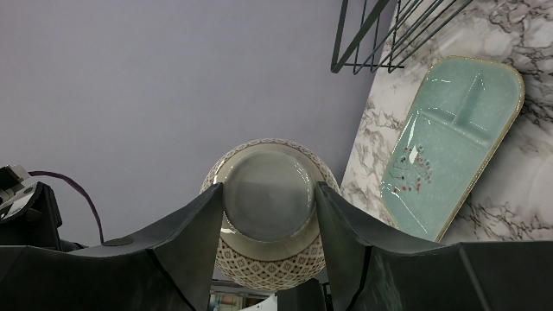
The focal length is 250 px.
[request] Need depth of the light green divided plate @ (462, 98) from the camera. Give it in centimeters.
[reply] The estimated depth of the light green divided plate @ (462, 98) from the camera is 28.4 centimeters.
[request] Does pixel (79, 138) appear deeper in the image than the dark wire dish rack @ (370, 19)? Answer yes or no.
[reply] Yes
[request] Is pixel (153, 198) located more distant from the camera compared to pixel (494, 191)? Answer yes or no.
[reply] Yes
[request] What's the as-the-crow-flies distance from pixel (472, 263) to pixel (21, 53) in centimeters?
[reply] The distance from pixel (472, 263) to pixel (21, 53) is 76.1 centimeters.
